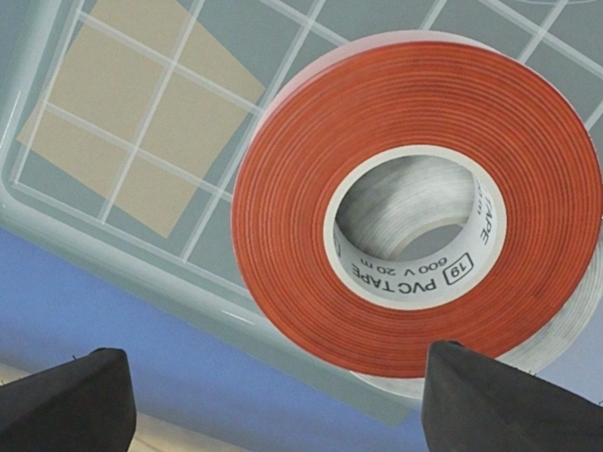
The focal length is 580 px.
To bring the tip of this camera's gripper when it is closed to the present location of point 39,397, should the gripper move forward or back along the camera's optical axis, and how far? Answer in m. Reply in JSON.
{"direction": "back", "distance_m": 0.021}

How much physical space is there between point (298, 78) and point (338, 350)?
0.191 ft

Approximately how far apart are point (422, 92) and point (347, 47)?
1.9 centimetres

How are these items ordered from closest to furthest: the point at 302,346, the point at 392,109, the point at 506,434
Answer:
the point at 506,434 < the point at 392,109 < the point at 302,346

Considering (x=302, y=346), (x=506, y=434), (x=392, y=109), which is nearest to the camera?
(x=506, y=434)

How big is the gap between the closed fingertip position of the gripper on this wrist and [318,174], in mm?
43

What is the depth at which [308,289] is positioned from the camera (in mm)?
121

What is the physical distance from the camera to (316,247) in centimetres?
11.7

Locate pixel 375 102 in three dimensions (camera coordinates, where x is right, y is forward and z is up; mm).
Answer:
(13, 104, 22)

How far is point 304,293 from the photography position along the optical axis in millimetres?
121

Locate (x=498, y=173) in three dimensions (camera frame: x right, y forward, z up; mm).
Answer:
(37, 109, 10)

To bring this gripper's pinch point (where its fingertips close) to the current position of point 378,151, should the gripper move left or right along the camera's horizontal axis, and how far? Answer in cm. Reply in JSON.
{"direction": "right", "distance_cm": 1.8}

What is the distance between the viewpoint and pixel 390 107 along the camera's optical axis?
10.5 centimetres

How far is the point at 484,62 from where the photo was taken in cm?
10.1

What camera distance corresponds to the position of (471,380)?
0.061m

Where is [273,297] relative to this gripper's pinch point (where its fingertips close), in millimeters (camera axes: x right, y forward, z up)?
(-3, 44, 2)

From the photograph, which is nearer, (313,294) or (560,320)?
(313,294)

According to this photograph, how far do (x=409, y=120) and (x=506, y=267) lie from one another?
1.46 inches

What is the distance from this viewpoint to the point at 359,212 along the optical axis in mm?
133

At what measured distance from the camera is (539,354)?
0.149 m

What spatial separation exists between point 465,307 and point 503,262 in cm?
1.2

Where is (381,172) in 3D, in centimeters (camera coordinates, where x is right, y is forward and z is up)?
(1.8, 12.9, 1.2)

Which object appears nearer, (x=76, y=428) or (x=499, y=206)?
(x=76, y=428)

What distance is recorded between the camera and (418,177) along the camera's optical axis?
0.424ft

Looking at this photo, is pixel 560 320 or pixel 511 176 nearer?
pixel 511 176

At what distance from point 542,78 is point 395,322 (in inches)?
2.19
